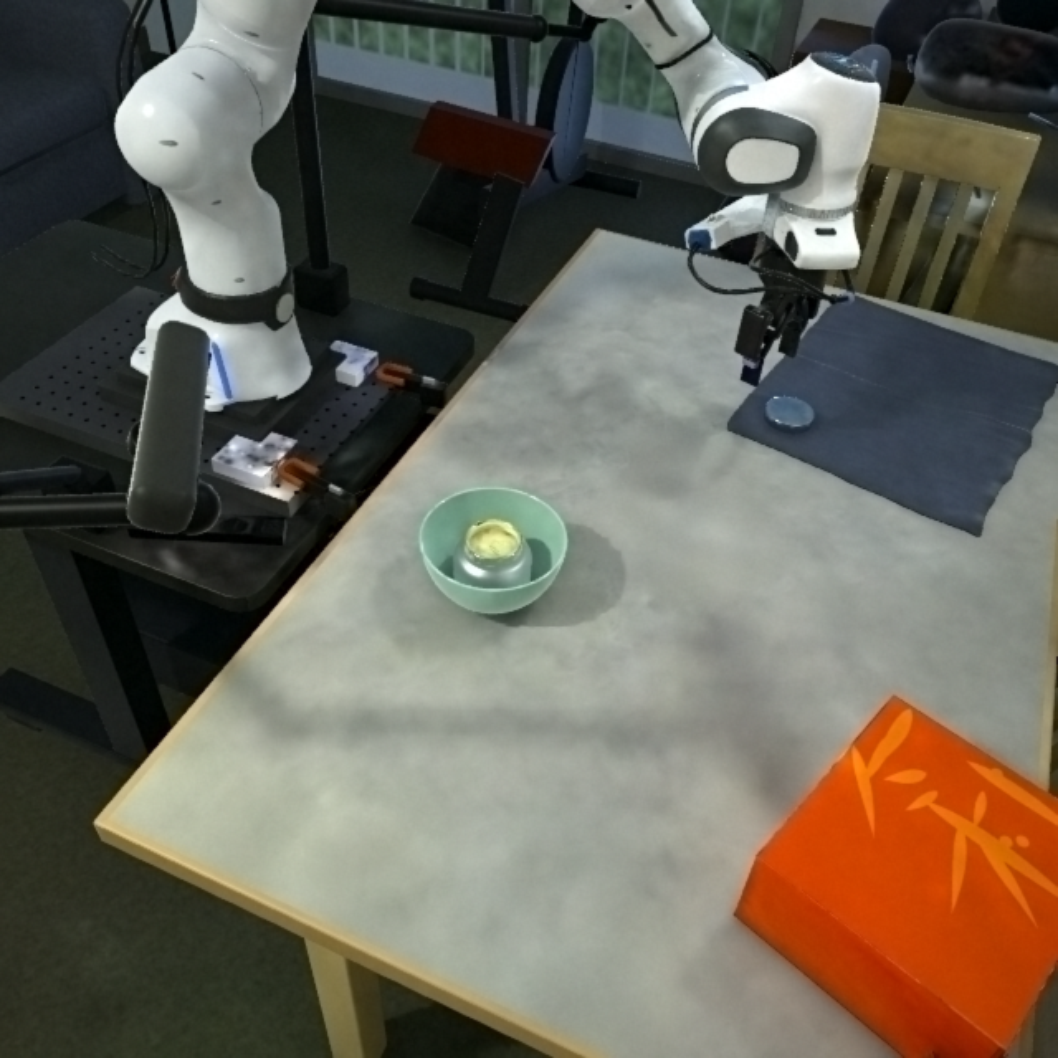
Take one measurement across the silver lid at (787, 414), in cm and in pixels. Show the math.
Real size ≈ 6.7 cm
Endpoints: (763, 414), (814, 414)
Apparent size = 814 - 763 = 51 px
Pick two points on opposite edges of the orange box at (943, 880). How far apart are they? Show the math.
Real size ≈ 23.2 cm
Endpoints: (840, 1004), (1027, 780)
Apparent size = sqrt((1027 - 840)^2 + (1004 - 780)^2) = 292 px
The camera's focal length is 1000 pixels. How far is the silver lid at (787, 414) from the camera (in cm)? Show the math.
Distance from the camera = focal length * real size / apparent size = 1000 * 6.7 / 51 = 131.4 cm
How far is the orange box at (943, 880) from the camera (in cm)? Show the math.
Distance from the camera = focal length * real size / apparent size = 1000 * 23.2 / 292 = 79.5 cm
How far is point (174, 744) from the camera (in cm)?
90.7
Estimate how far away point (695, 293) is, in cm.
152.5
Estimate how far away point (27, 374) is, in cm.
129.1
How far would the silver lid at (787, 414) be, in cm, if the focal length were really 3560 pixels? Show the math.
Distance from the camera = focal length * real size / apparent size = 3560 * 6.7 / 51 = 467.7 cm
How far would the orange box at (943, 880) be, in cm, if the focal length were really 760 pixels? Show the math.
Distance from the camera = focal length * real size / apparent size = 760 * 23.2 / 292 = 60.4 cm
